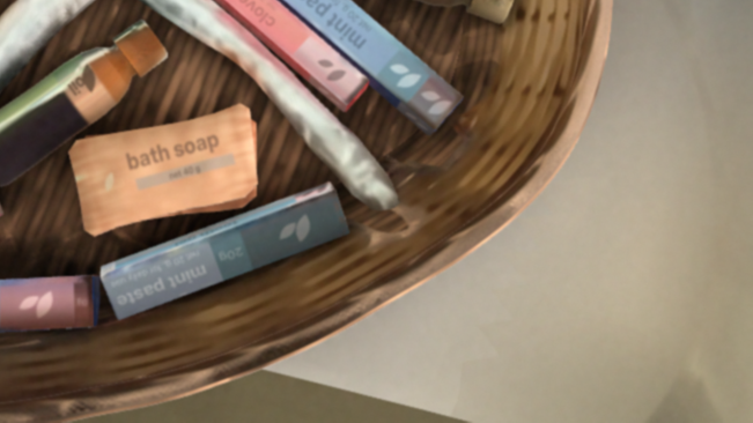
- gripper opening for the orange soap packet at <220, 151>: 3.9 centimetres
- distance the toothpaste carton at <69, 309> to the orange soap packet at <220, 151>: 9.6 centimetres
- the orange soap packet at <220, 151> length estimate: 7.9 centimetres
